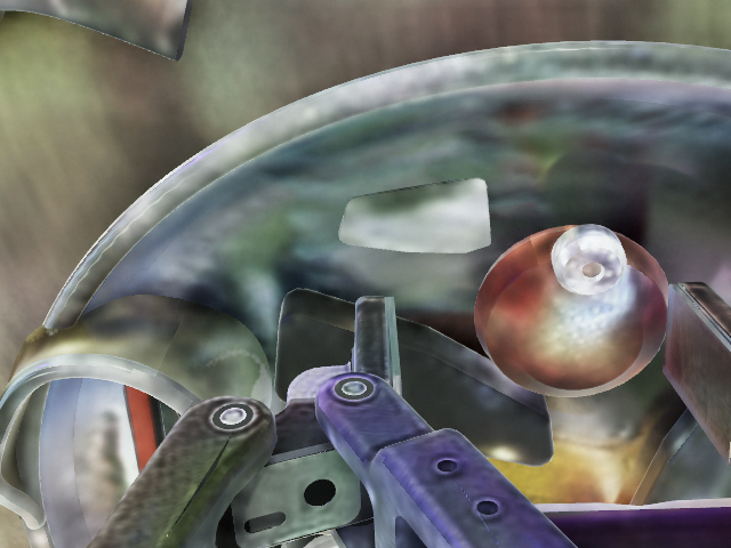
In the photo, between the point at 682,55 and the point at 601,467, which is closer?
the point at 682,55

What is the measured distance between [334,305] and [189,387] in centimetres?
4.4

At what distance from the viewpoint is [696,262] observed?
7.67 inches

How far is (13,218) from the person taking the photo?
0.21 metres

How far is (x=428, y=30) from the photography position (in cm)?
18.4

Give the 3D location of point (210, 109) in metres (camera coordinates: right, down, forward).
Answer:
(-0.039, -0.041, 0.195)

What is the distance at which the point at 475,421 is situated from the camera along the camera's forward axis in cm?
21.0

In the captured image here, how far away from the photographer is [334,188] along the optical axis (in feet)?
0.60

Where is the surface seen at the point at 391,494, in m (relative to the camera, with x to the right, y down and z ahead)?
(0.003, 0.027, 0.097)

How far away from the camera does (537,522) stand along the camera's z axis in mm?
84

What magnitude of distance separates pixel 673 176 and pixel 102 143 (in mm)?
140

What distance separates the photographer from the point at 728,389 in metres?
0.13

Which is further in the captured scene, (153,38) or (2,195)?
(2,195)

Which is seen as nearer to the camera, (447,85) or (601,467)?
(447,85)

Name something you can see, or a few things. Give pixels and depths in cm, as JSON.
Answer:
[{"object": "reddish-brown sphere", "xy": [546, 305], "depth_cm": 17.4}, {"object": "small pale grey slab", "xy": [465, 227], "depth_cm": 19.1}]

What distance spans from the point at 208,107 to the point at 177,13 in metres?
0.04

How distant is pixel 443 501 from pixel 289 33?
13.0cm

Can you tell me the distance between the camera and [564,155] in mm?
176
